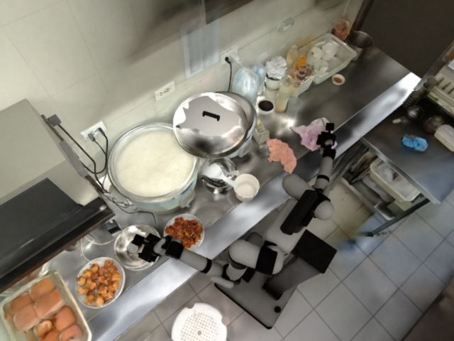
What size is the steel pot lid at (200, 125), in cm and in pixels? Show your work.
True span ≈ 38.8 cm
Edges: (173, 125), (248, 125)
Span in pixels = 248 - 173 = 75 px
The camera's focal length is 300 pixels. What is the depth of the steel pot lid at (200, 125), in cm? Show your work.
Distance = focal length · true span / span in pixels = 300 · 38.8 / 75 = 155.2 cm
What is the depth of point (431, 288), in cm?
230.2
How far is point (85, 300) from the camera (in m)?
1.398
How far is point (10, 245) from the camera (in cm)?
111.4
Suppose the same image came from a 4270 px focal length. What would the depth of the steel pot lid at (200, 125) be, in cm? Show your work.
Distance = focal length · true span / span in pixels = 4270 · 38.8 / 75 = 2209.0 cm
